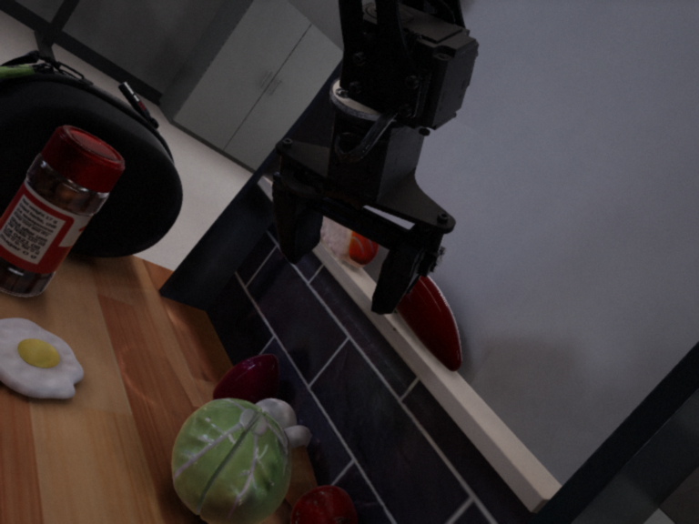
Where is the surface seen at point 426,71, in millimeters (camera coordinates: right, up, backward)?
(28, 70, -210)

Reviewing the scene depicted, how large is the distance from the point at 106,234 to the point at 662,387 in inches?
14.92

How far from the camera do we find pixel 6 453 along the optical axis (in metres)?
0.25

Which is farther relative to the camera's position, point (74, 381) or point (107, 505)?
point (74, 381)

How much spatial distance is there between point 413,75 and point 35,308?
10.99 inches

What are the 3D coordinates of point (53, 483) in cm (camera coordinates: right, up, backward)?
(-13.2, -9.9, -25.6)

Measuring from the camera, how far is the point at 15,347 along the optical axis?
11.88 inches

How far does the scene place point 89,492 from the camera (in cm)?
26.5

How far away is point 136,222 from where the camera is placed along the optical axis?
44.2 centimetres

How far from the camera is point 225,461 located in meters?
0.28

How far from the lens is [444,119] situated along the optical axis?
0.762 ft

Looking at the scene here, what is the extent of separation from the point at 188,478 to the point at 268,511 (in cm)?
4.4

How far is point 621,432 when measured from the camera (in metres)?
0.22

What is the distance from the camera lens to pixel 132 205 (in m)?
0.43

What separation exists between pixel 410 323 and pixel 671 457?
144 mm

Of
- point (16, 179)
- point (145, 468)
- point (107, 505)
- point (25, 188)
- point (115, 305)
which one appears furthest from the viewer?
point (115, 305)

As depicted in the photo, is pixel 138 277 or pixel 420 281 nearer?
pixel 420 281
